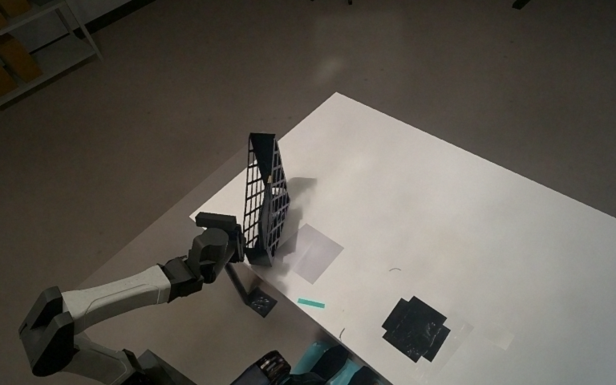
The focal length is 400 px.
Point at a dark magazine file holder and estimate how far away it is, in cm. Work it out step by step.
Position in the image: (266, 151)
Endpoints: (263, 266), (271, 134)
Size in the image = sqrt((271 - 263)^2 + (266 - 134)^2) = 132 px
Physical size ≈ 38.0 cm
Distance = focal length * physical size / size in the image = 400 * 38.0 / 132 = 115.2 cm
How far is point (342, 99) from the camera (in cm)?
160.3
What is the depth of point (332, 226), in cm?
123.6
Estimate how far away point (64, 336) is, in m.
0.67
